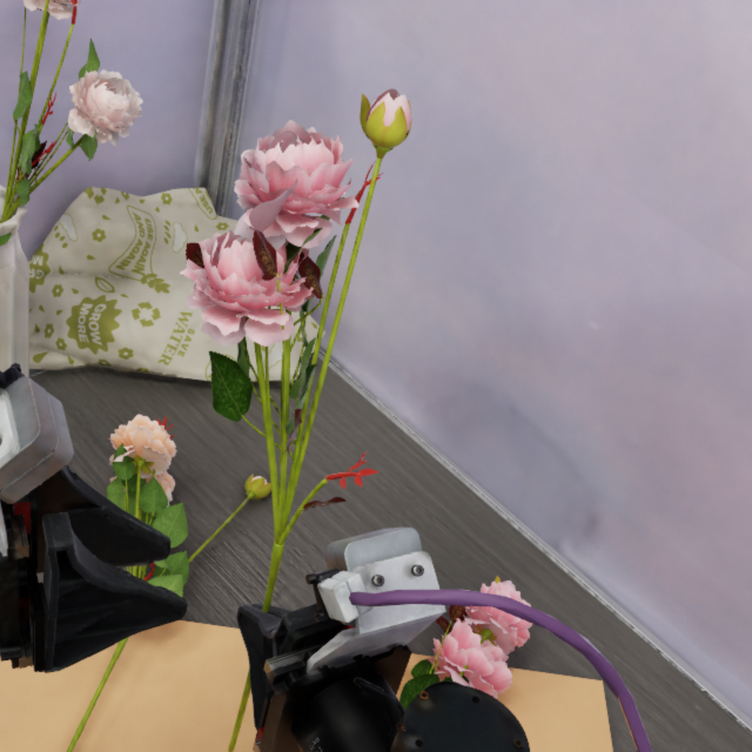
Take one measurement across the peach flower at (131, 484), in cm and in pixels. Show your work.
Physical size ~ 6.4 cm
Endpoints: (107, 488), (172, 478)
Size in the image = sqrt((172 - 107)**2 + (488 - 478)**2) = 66 px
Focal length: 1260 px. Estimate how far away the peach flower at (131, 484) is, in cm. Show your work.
Depth = focal length * physical size / size in the image = 1260 * 6.4 / 66 = 122.2 cm
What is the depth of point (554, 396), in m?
1.176
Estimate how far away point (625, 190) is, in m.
1.029
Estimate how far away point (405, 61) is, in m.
1.165
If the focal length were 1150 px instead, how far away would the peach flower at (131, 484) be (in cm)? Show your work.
Depth = focal length * physical size / size in the image = 1150 * 6.4 / 66 = 111.5 cm
